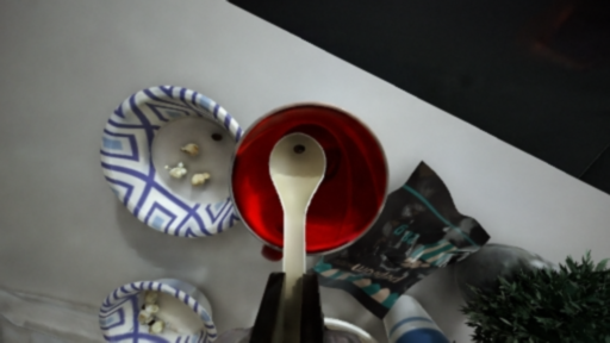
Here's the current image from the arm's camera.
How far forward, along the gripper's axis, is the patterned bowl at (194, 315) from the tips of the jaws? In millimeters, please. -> About 169 millimeters along the axis.
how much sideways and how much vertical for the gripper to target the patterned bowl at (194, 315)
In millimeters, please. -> Needs 154 millimeters to the left and 163 millimeters down to point at the patterned bowl at (194, 315).
